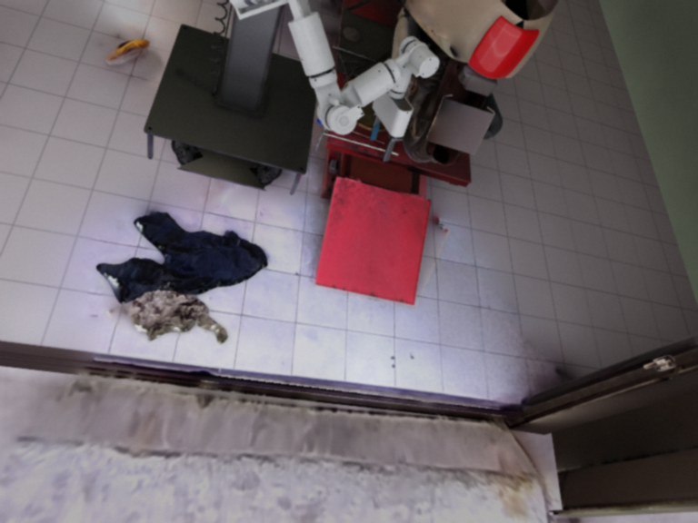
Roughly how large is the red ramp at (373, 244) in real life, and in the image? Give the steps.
Real size ~ 45.2 cm
Edge pixels: (363, 294), (385, 188)
Size in pixels = sqrt((385 - 363)**2 + (294 - 188)**2) = 108 px
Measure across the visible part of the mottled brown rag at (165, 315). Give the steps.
Real size ~ 26.5 cm
Edge pixels: (129, 314), (210, 317)
Size in pixels = sqrt((210 - 129)**2 + (317 - 314)**2) = 81 px
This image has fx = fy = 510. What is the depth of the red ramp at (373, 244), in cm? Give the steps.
Depth = focal length * real size / size in pixels = 510 * 45.2 / 108 = 213.4 cm
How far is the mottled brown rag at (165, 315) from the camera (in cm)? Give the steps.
Depth = focal length * real size / size in pixels = 510 * 26.5 / 81 = 166.9 cm
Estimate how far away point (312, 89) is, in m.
2.081
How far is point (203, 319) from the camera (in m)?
1.786
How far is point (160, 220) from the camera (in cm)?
189.7
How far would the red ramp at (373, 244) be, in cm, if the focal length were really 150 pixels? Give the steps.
Depth = focal length * real size / size in pixels = 150 * 45.2 / 108 = 62.8 cm
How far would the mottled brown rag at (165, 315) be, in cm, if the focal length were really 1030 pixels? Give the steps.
Depth = focal length * real size / size in pixels = 1030 * 26.5 / 81 = 337.0 cm
